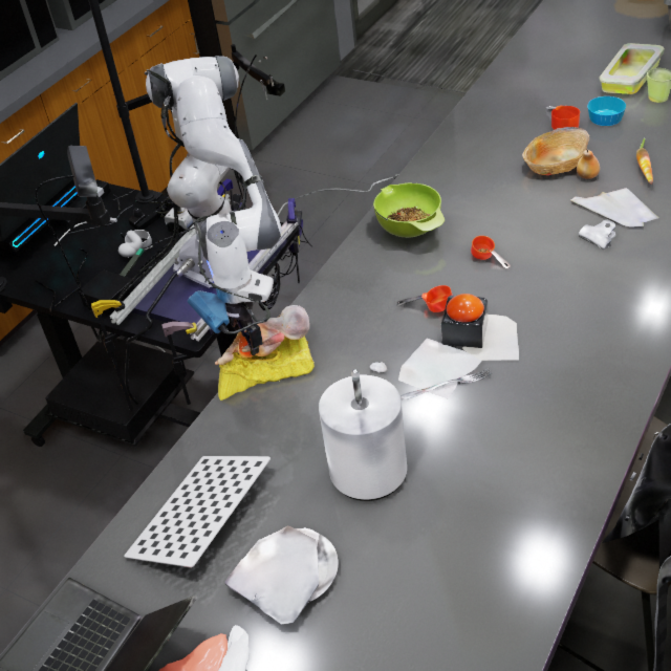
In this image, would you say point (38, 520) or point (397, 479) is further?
point (38, 520)

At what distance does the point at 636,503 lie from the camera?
2.052m

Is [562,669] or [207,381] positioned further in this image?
[207,381]

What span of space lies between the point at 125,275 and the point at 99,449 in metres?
0.937

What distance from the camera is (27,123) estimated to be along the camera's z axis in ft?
12.466

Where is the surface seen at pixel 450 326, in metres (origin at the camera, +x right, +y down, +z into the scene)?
(0.278, -0.022, 2.413)

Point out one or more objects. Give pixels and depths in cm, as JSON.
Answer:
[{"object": "checkered calibration board", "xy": [180, 523], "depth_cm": 210.1}, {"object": "plate", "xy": [275, 581], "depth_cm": 196.3}, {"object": "lime green mixing bowl", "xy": [405, 191], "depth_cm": 285.8}, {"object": "white napkin", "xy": [425, 371], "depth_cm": 240.0}]

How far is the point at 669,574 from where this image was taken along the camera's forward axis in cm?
196.7

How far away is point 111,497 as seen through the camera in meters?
3.416

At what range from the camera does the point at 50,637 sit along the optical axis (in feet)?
6.410

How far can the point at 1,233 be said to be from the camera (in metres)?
2.980

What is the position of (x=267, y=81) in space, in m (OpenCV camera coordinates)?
(-0.198, -0.743, 2.909)

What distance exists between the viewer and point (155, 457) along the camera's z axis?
3530 millimetres

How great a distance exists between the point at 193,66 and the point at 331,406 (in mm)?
890

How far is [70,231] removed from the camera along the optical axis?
3.154m

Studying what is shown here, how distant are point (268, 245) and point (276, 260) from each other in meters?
0.680

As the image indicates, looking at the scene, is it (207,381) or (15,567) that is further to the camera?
(207,381)

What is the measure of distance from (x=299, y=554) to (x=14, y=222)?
1561mm
